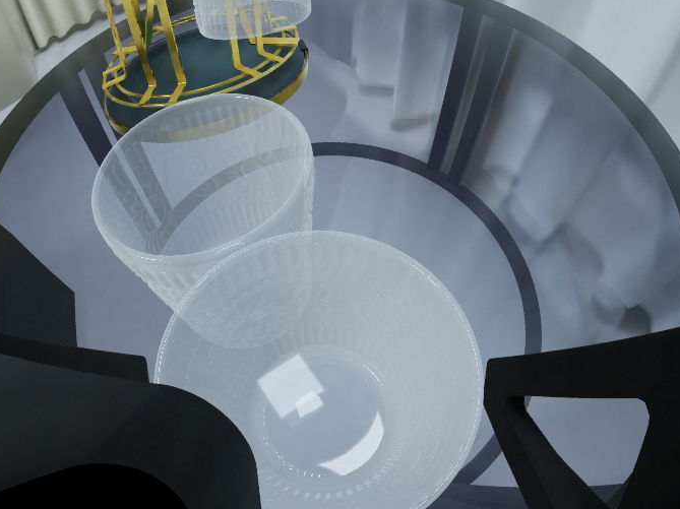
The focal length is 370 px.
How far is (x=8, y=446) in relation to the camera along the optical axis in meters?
0.011

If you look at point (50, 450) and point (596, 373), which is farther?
point (596, 373)

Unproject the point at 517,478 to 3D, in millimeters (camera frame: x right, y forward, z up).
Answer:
(44, 72, -55)

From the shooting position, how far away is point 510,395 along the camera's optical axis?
83 millimetres

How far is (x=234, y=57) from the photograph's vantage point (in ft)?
0.799

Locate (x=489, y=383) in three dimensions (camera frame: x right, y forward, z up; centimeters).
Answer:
(4.2, 9.5, -3.7)

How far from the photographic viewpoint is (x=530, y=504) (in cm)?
6.5

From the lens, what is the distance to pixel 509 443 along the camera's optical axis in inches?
3.11

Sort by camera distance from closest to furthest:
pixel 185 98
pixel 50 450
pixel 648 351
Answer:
pixel 50 450 < pixel 648 351 < pixel 185 98

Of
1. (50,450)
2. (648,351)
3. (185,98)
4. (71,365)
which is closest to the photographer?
(50,450)

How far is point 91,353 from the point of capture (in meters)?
0.069

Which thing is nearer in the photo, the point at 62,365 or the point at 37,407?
the point at 37,407

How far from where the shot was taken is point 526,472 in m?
0.070

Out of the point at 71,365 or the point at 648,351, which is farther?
the point at 71,365

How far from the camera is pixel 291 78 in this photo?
0.281m

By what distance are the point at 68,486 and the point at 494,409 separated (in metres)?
0.097

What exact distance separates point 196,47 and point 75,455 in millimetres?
401

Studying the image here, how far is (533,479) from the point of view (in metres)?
0.066

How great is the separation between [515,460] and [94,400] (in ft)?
0.301

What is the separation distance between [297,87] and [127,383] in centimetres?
30.6

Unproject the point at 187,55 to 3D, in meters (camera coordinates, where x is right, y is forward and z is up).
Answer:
(-0.151, 0.310, 0.197)
